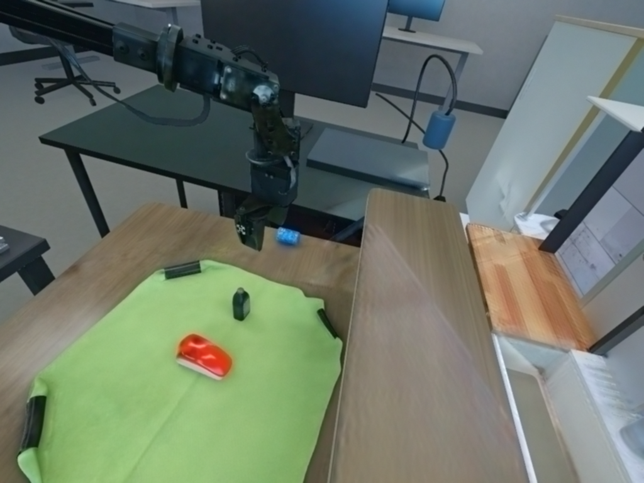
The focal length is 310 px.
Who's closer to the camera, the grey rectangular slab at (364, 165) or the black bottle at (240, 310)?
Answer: the black bottle
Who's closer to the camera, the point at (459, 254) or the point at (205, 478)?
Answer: the point at (205, 478)
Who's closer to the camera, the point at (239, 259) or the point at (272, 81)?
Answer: the point at (272, 81)
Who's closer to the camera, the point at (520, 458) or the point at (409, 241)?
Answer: the point at (520, 458)
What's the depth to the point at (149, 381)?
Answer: approximately 33.0 cm
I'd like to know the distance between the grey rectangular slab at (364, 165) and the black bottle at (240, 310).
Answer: approximately 65.6 cm
